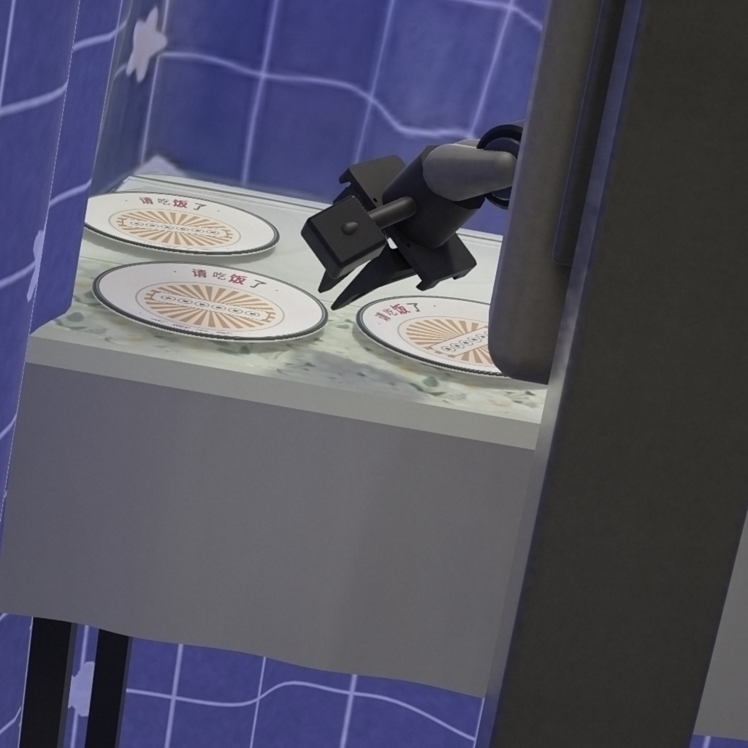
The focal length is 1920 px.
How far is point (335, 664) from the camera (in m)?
1.42
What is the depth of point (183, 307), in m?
1.45
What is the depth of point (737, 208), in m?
0.89
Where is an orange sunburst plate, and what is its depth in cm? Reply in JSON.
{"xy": [269, 316], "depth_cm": 146.2}
